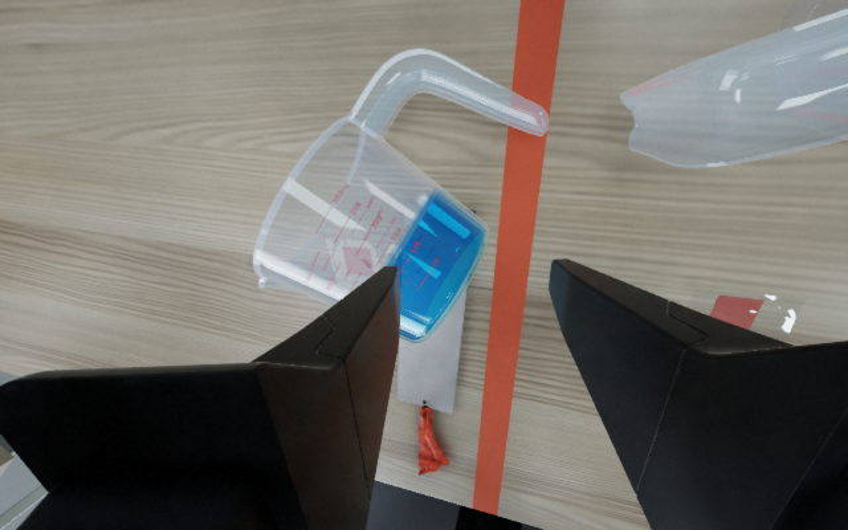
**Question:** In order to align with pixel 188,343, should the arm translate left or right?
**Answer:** left

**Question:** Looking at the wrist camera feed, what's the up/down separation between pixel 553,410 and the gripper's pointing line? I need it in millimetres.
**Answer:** down by 149

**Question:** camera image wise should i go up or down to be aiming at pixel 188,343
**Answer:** down

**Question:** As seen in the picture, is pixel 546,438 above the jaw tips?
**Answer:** No.

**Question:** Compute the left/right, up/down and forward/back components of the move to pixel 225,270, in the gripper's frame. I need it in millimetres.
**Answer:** left by 168 / down by 85 / forward by 165

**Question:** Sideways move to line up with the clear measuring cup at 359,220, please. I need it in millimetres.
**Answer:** left by 41

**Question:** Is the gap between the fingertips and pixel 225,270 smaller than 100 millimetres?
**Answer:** No.

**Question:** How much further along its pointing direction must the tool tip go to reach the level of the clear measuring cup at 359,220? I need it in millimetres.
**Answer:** 50

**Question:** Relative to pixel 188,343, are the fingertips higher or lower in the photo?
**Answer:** Higher.

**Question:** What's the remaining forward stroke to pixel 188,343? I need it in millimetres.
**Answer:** 175

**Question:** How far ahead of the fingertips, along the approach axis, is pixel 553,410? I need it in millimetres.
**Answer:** 86

